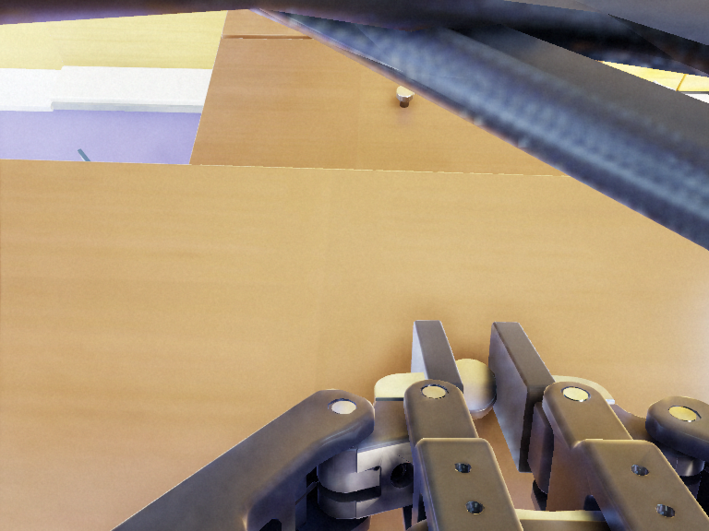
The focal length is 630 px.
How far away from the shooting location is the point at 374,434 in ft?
0.392

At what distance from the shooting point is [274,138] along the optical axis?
521mm

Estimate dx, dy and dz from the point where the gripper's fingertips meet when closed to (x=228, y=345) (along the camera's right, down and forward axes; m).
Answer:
(-0.067, -0.001, 0.015)

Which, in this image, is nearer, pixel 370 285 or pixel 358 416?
pixel 358 416

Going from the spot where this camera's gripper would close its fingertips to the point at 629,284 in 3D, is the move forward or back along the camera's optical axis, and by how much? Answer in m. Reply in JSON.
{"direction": "forward", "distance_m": 0.025}

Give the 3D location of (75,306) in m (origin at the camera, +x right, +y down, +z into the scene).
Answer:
(-0.086, 0.013, 0.193)

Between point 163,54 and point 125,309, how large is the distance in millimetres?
1083

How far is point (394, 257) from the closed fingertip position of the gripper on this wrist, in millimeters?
45

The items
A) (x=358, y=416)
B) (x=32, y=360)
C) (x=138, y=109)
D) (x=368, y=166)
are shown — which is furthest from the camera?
(x=138, y=109)

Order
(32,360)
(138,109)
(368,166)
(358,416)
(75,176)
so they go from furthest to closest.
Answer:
1. (138,109)
2. (368,166)
3. (75,176)
4. (32,360)
5. (358,416)

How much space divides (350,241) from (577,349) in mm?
77

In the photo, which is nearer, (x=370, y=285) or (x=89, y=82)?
(x=370, y=285)

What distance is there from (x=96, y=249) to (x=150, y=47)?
1.059 m

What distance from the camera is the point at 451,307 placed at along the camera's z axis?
0.628 ft

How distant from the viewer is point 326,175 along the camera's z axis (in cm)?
22.2

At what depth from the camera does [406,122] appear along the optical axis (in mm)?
530

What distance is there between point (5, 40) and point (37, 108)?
0.449 feet

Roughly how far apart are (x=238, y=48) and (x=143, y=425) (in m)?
0.487

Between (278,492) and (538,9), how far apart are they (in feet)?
0.297

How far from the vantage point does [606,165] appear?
0.069 ft

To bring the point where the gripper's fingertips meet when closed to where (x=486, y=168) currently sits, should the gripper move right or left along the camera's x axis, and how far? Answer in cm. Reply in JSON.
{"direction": "right", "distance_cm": 7.4}

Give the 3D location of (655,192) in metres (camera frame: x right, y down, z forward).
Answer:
(0.009, -0.002, 0.020)

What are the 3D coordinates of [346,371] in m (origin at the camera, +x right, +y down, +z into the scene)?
(-0.002, 0.031, 0.180)

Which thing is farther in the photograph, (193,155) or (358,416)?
(193,155)

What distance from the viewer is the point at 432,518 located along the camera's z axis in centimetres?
8.5

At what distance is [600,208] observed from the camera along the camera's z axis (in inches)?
8.35

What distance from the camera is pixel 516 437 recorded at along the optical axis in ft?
0.460
